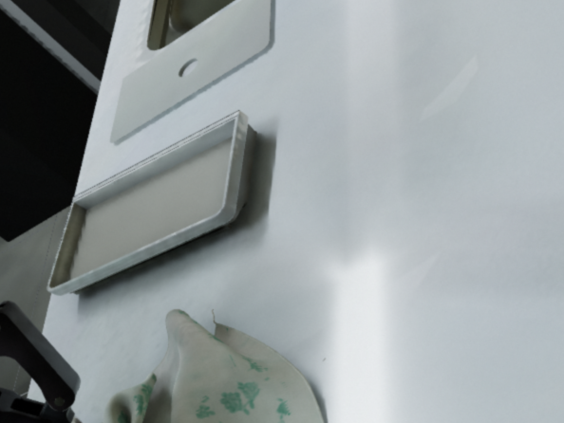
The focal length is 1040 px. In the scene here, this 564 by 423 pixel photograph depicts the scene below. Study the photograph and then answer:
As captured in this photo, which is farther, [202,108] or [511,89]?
[202,108]

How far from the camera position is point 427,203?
583mm

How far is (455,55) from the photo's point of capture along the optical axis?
0.649 m

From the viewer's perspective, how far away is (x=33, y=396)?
2.378 ft

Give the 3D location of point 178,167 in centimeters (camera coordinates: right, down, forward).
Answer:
(-7.5, -3.2, 75.9)

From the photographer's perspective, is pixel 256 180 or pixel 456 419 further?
pixel 256 180

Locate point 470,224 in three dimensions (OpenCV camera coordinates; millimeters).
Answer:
(98, 7, 552)

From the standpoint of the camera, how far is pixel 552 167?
1.771ft

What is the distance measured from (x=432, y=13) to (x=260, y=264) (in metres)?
0.199

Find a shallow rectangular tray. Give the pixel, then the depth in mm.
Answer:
[194, 191], 725 mm

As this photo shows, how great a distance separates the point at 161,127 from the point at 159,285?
0.594ft

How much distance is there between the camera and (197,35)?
89.2 cm

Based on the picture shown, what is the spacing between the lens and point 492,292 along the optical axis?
0.514 m

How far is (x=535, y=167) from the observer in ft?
1.796

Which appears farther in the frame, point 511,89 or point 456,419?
point 511,89

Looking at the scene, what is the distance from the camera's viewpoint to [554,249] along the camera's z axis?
505 mm

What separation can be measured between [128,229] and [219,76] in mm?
152

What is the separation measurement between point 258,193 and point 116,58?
351 millimetres
